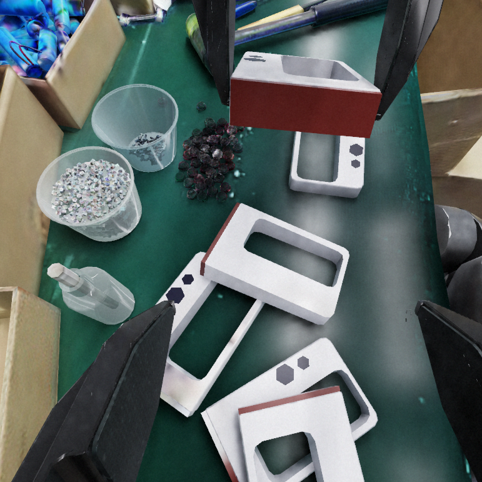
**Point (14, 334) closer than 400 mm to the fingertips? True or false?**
true

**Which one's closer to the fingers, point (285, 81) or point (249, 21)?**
point (285, 81)

